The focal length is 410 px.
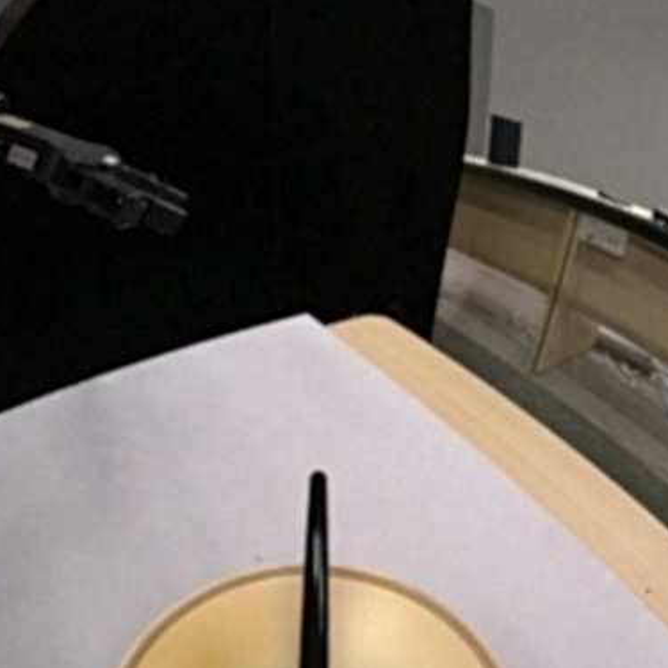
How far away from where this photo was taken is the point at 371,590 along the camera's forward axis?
84 mm

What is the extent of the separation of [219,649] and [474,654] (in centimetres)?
5.8

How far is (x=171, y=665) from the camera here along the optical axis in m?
0.064

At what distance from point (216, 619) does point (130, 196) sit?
0.650 ft

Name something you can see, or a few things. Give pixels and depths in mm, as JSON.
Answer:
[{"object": "black makeup brush", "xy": [317, 517], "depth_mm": 98}]

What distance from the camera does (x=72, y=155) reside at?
18.6 centimetres

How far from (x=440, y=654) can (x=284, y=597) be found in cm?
4.0

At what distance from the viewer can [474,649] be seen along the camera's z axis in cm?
7.0

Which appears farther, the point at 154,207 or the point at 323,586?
the point at 154,207

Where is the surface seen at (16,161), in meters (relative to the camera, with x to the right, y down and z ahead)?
(-0.184, -0.116, 0.185)

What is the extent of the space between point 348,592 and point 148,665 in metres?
0.051

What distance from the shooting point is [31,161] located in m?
0.189

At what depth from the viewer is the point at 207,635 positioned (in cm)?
7.2

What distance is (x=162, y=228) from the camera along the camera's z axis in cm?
22.0

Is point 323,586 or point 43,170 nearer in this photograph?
point 323,586

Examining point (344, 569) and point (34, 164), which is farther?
point (34, 164)

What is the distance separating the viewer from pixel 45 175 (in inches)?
7.69

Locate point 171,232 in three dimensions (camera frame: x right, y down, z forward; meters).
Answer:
(-0.091, -0.061, 0.223)
